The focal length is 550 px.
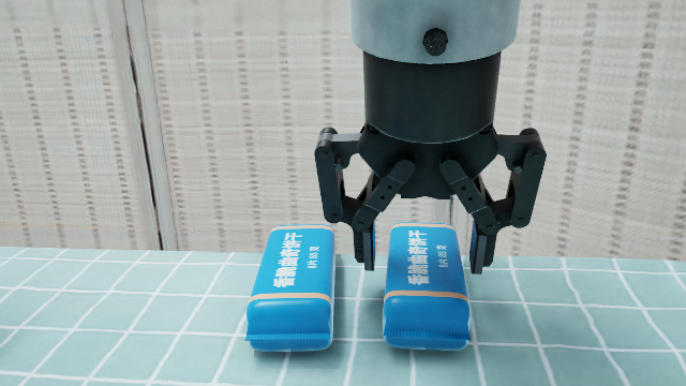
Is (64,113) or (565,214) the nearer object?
(565,214)

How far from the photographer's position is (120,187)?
0.91 metres

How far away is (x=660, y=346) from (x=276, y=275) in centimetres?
24.4

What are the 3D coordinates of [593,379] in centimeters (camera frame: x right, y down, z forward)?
(14.2, 10.6, 30.9)

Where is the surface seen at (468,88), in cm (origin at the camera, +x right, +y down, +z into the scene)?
(6.4, -5.3, 27.6)

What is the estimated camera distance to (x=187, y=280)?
1.420 ft

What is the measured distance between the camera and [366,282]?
417 millimetres

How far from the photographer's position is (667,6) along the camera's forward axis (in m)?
0.60

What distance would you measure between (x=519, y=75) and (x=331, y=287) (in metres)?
0.49

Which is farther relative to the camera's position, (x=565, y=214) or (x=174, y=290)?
(x=565, y=214)

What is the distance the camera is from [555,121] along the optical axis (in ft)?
2.33

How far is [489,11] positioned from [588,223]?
0.55 m

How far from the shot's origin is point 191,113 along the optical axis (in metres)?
0.85

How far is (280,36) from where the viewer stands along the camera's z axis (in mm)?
799

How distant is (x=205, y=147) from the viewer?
0.87 meters

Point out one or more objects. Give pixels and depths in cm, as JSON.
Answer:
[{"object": "biscuit packet", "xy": [414, 276], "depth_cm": 35.6}]

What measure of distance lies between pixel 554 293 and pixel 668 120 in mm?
355
